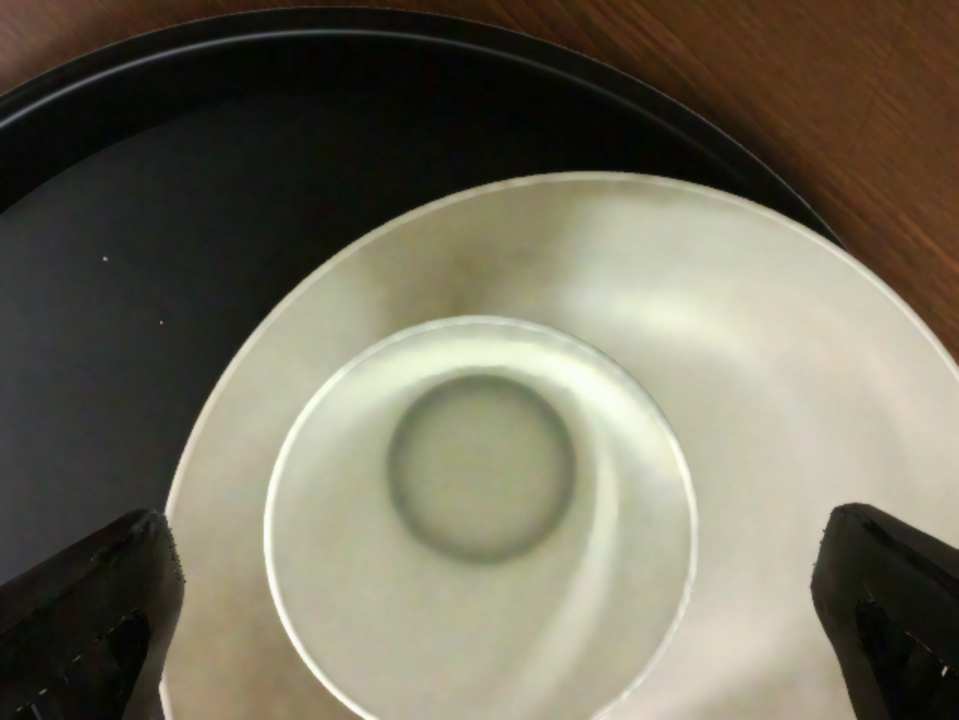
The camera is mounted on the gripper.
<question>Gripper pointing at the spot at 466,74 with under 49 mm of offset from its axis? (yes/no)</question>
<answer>yes</answer>
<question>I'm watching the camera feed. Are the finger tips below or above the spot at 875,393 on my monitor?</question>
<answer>The finger tips appear below the spot at 875,393 in the photo.</answer>
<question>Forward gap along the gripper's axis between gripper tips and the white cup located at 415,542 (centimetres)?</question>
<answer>Around 7.5 cm forward.</answer>
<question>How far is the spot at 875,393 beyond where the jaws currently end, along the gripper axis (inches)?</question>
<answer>3.3 in in the pointing direction.</answer>
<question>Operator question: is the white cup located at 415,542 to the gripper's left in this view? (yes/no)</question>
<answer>yes</answer>
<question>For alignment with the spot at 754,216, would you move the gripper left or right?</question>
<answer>Confirmed: right.</answer>
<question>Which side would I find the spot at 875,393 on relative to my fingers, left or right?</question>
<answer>Confirmed: right.</answer>
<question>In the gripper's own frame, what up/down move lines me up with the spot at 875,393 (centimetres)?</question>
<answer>Go 3.1 cm down.</answer>
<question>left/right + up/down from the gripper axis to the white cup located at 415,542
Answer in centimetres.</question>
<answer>You'd move 2.1 cm left and 7.5 cm down.</answer>
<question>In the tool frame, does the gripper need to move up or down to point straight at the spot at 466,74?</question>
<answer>It's up.</answer>
